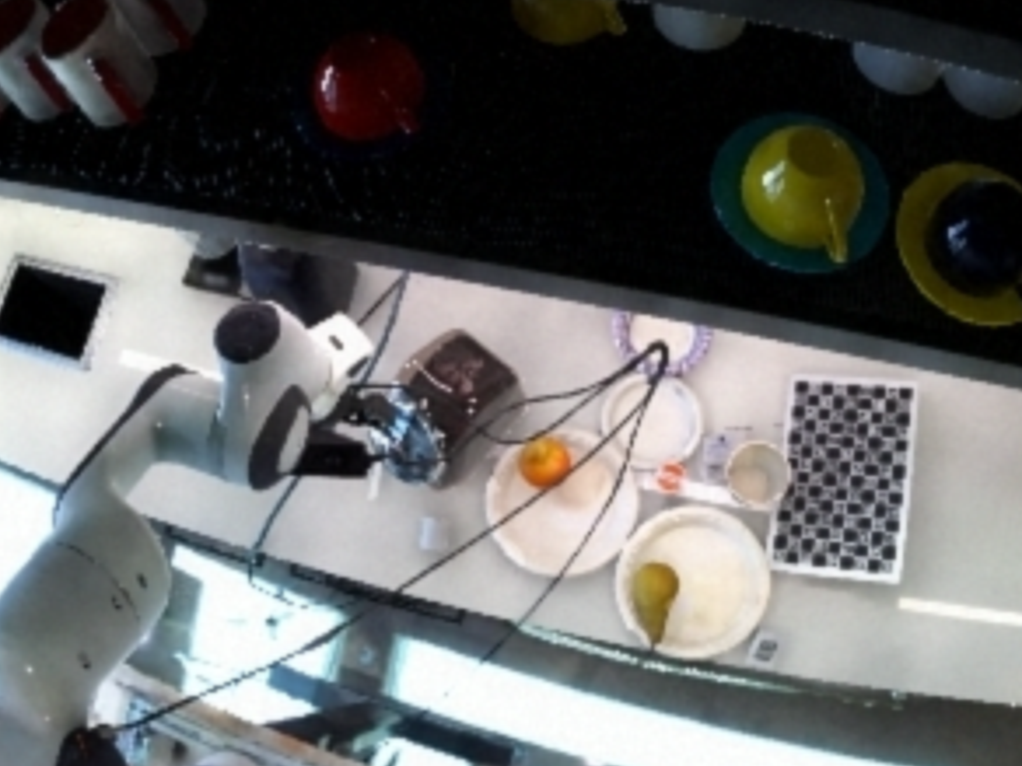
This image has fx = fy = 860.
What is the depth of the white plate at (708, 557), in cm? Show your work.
Real size ≈ 22.0 cm
Edges: (637, 528), (745, 636)
Size in pixels = √((745 - 637)² + (636 - 528)²) = 153 px
Distance from the camera = focal length · real size / size in pixels = 860 · 22.0 / 153 = 123.7 cm
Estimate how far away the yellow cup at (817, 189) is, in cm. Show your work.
Real size ≈ 9.2 cm
Edges: (745, 164), (860, 205)
Size in pixels = √((860 - 745)² + (205 - 164)²) = 122 px
Distance from the camera = focal length · real size / size in pixels = 860 · 9.2 / 122 = 64.9 cm
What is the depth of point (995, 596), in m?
1.169
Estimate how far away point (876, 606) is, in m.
1.176
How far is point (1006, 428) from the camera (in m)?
1.257
